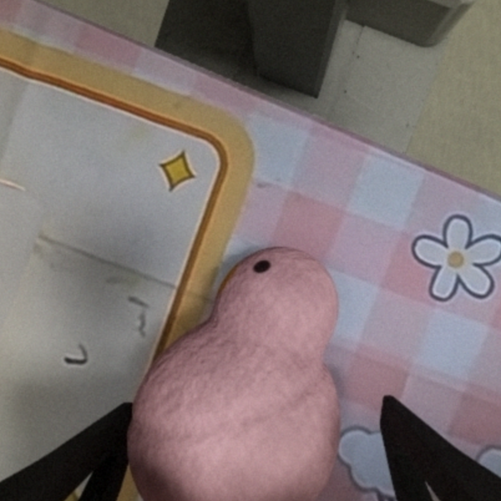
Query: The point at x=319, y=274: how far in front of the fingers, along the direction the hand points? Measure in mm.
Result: 10 mm
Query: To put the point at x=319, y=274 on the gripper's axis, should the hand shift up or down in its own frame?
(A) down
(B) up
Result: B
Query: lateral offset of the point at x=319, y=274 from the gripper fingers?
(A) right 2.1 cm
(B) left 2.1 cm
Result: A
